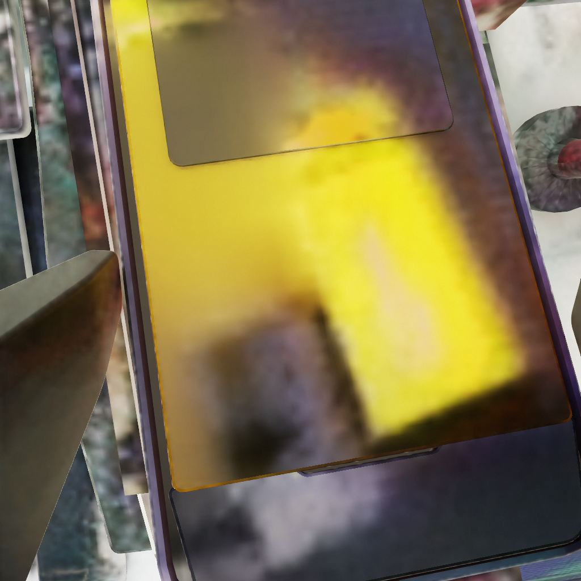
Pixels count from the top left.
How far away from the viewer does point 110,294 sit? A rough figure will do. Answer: 0.11 m
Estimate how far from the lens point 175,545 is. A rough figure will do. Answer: 0.10 m
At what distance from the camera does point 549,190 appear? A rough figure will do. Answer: 0.22 m
